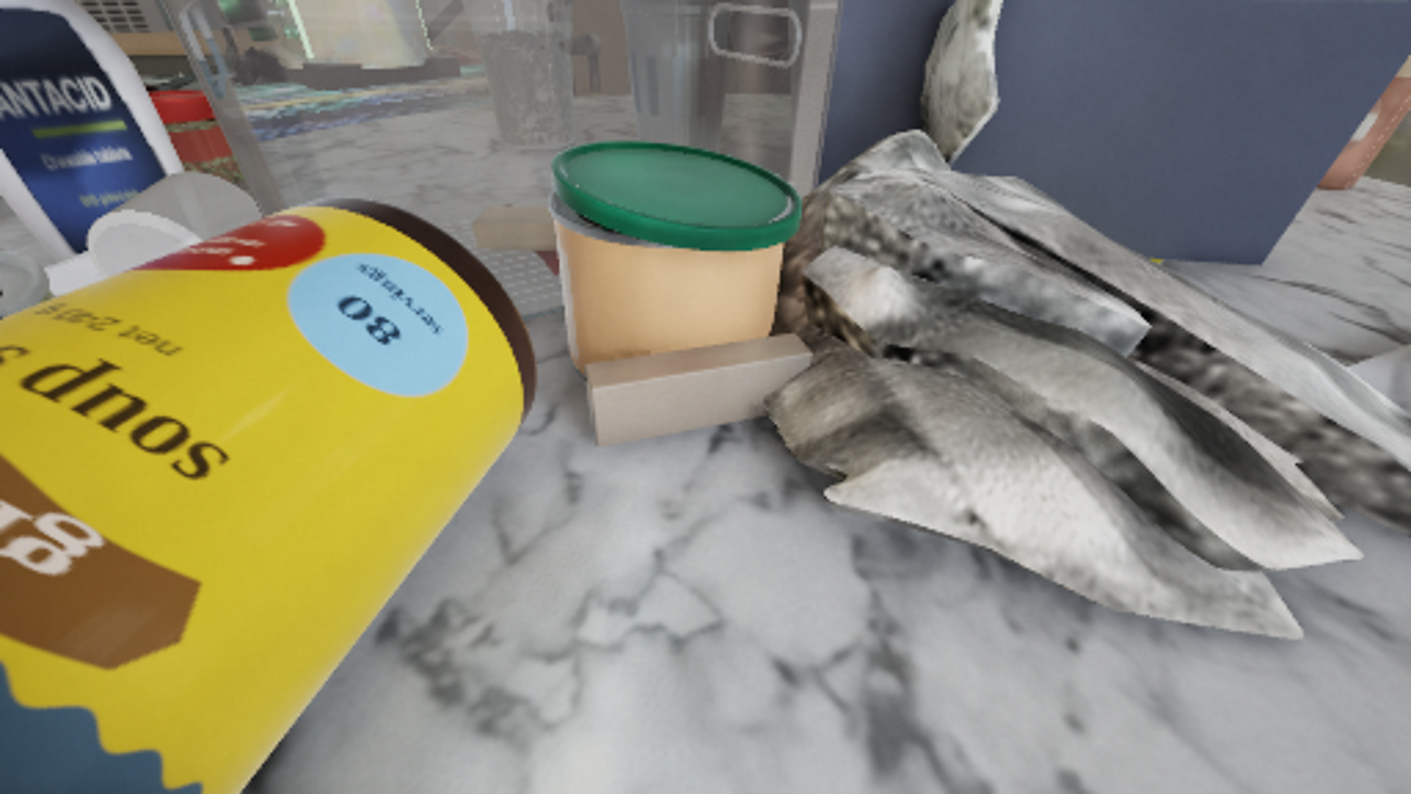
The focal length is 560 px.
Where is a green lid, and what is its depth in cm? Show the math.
Pixel: (602, 172)
Edge pixels: (551, 175), (801, 216)
Size in the image = √((801 − 551)² + (216 − 175)²) = 253 px
True size ≈ 8.0 cm
Distance from the camera = focal length × true size ÷ size in the image = 560 × 8.0 ÷ 253 = 17.7 cm
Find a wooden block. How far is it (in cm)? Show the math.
Pixel: (651, 409)
Edge pixels: (590, 406), (801, 371)
Size in the image = √((801 − 590)² + (406 − 371)²) = 214 px
True size ≈ 7.2 cm
Distance from the camera = focal length × true size ÷ size in the image = 560 × 7.2 ÷ 214 = 18.8 cm
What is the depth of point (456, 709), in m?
0.118
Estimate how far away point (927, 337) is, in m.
0.175
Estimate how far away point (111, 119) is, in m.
0.252
